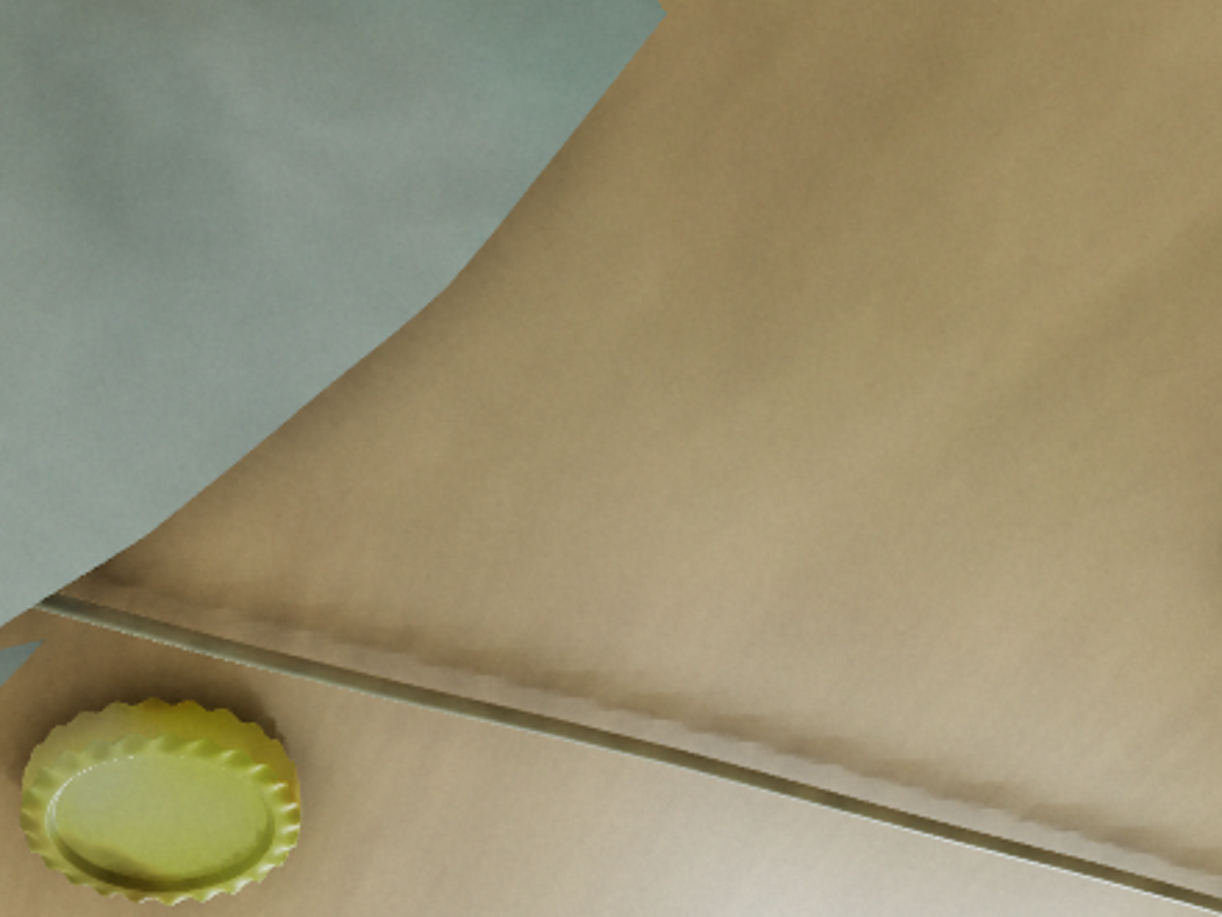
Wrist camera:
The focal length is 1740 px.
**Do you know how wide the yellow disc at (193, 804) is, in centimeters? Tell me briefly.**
The span of the yellow disc at (193, 804) from edge to edge is 3.1 centimeters.

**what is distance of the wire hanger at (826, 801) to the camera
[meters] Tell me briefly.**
From the lens, the wire hanger at (826, 801) is about 0.207 meters away.

